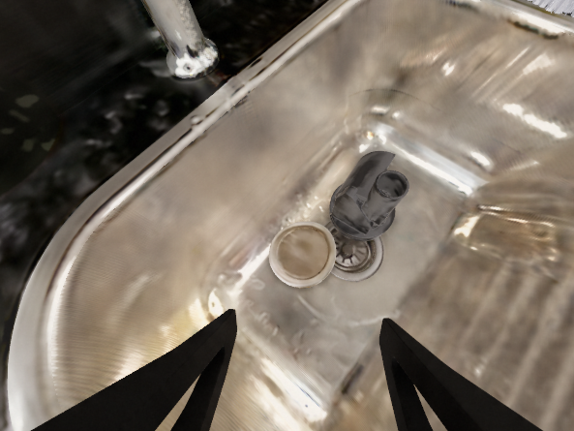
How far is the plastic attachment near column 375, row 194 from where the picture was taken? Tell me briefly. Answer: It's 0.217 metres away.
How far is the spot at column 99, row 206 from where the picture was taken? Tell me briefly. Answer: It's 0.150 metres away.
How far is the round sink strainer lid near column 293, row 249 from where the picture was taken? Tell me briefly. Answer: It's 0.324 metres away.
How far is the spot at column 91, row 3 from where the picture was taken? Tell me briefly. Answer: It's 0.158 metres away.
How far is the spot at column 99, row 230 from where the picture was taken? Tell me briefly. Answer: It's 0.153 metres away.
How far is the silver tap spout near column 171, row 7 from where the picture was taken? Tell me briefly. Answer: It's 0.148 metres away.
How much farther than the spot at column 270, row 56 is the spot at column 307, row 69 from the camera? Tell me briefly. Answer: Around 0.030 metres deeper.
Give me the range from the camera to the spot at column 55, row 244. Tell me briefly. Answer: Estimated at 0.144 metres.
